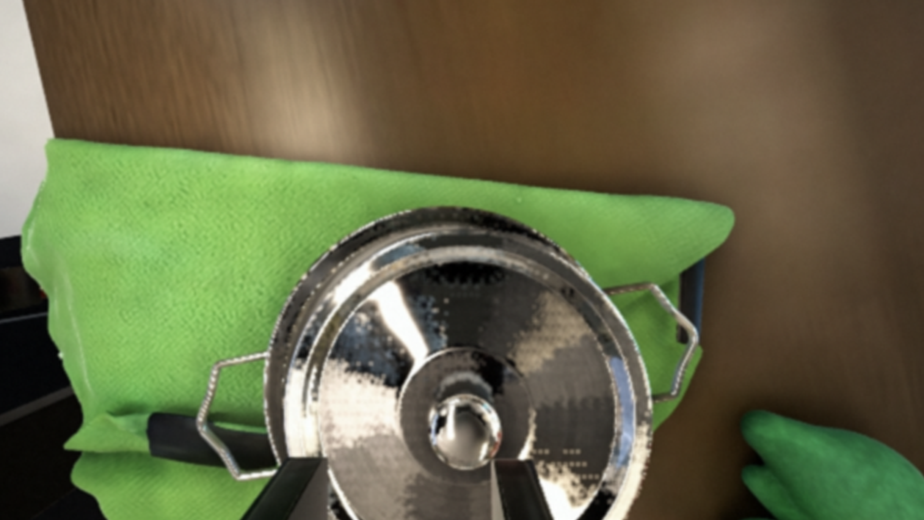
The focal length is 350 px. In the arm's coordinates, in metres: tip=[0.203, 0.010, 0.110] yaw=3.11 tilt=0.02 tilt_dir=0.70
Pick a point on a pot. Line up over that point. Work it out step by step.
Pot: at (396, 230)
Spot straight below the gripper: (420, 429)
Gap right in the picture ≈ -0.008 m
Gap up in the picture ≈ 0.052 m
Picture right, in the arm's axes = (cos(yaw), sin(yaw)) = (cos(3.11), sin(3.11)) = (-1.000, 0.032)
Picture up, in the arm's axes = (-sin(yaw), cos(yaw)) = (-0.032, -1.000)
Move = gap right × picture right + gap up × picture up = -0.008 × (-1.000, 0.032) + 0.052 × (-0.032, -1.000) = (0.006, -0.052) m
New position = tip + move = (0.203, 0.010) + (0.006, -0.052) = (0.209, -0.042) m
Distance to move = √(0.006² + (-0.052)²) = 0.052 m
Lined up already (within 0.02 m)? 0.052 ≥ 0.02, so no
